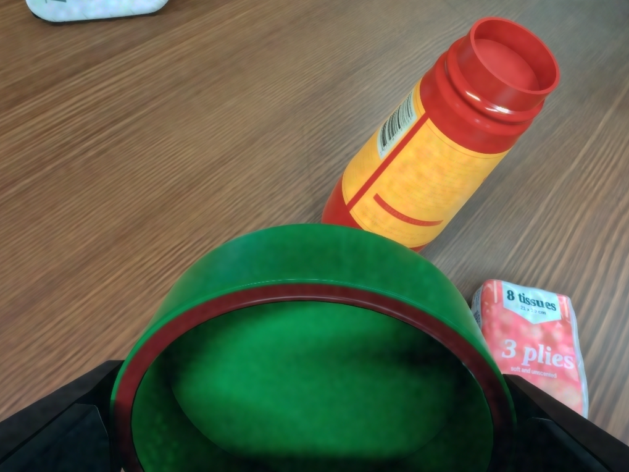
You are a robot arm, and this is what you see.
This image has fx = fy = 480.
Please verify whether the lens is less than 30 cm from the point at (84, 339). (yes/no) yes
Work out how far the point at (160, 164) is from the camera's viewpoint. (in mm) 282
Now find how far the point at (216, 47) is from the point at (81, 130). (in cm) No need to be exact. 11
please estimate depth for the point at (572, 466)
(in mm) 68
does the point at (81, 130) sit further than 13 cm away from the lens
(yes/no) yes
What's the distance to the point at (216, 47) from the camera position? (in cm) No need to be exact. 34
